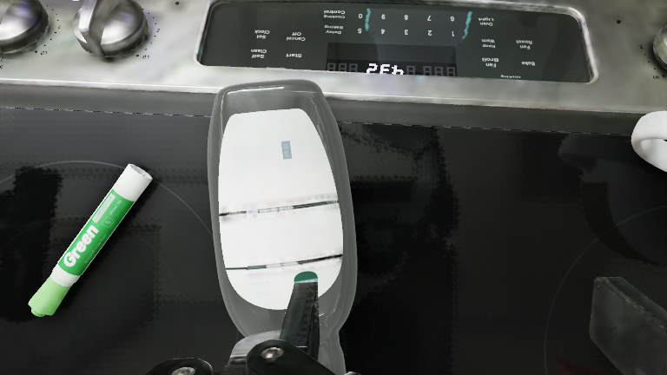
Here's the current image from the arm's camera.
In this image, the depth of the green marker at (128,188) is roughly 33 centimetres.
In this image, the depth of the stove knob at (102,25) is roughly 34 centimetres.
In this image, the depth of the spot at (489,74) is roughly 35 centimetres.
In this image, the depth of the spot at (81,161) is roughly 35 centimetres.
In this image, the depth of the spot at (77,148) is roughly 35 centimetres.
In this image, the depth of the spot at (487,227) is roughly 33 centimetres.
